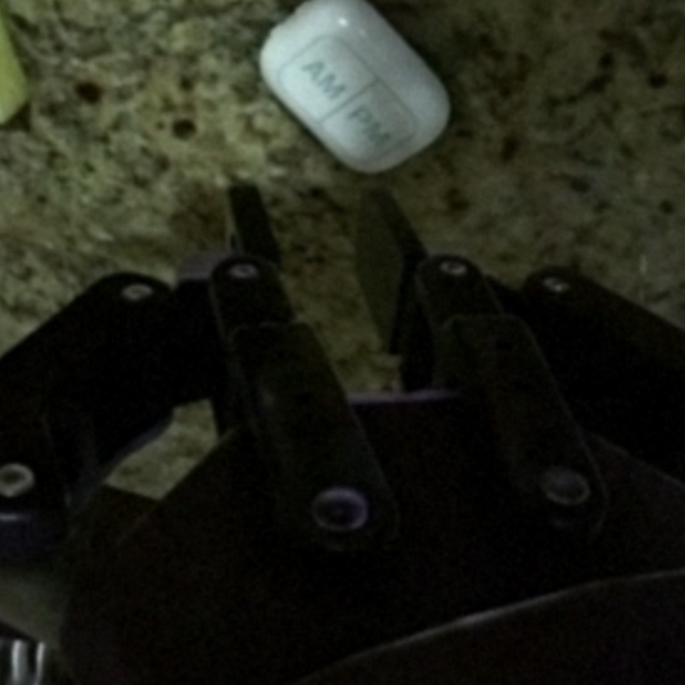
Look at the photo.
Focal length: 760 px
**Distance of the surface at (165, 55) relative to the small white case at (400, 112)?
A. 0.092 metres
B. 0.039 metres
C. 0.060 metres**
A.

**The small white case at (400, 112) nearer to the lens than the surface at (361, 418)?
A. Yes
B. No**
B.

**For this image, determine the depth of the surface at (132, 219).
A. 0.320 metres
B. 0.617 metres**
A.

**Depth estimate for the surface at (269, 172), please.
A. 0.281 metres
B. 0.153 metres
C. 0.948 metres
D. 0.517 metres**
A.

**Measure how far the surface at (361, 418) and the surface at (132, 219) are from each other.
A. 0.151 metres
B. 0.403 metres
C. 0.247 metres**
C.

**i need the depth for the surface at (165, 55)
A. 0.251 metres
B. 0.139 metres
C. 0.077 metres**
A.

**Quick check: how far is the surface at (209, 557) from the surface at (269, 172)?
A. 0.138 metres
B. 0.222 metres**
B.

**Taking the surface at (209, 557) as the reference, how far behind it is the surface at (48, 663) in depth?
A. 0.957 metres
B. 0.550 metres**
B.

